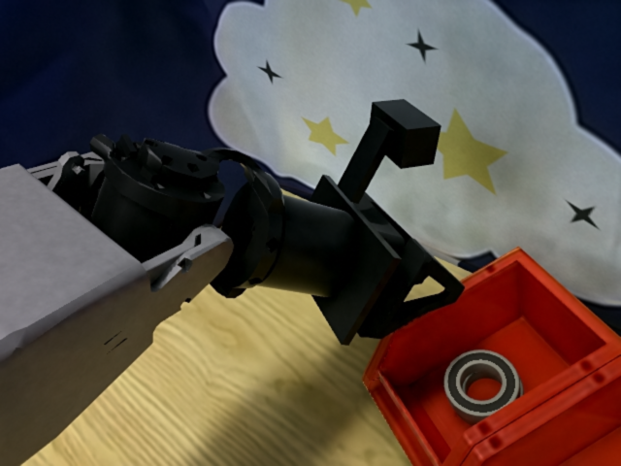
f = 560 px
Work out how far the spot at pixel (x=462, y=223) is from the silver black bearing near (x=511, y=382). (in m) No need to be exact. Leave out the unit. -> 0.15
What's the range from the camera to the silver black bearing near (x=511, y=382) (m)? No need to be exact. Leave out the unit. -> 0.41
Estimate, in the real 3D scene, the distance from the spot at pixel (x=378, y=373) to the spot at pixel (x=309, y=424). (in m) No need to be exact. Leave out the unit. -> 0.08
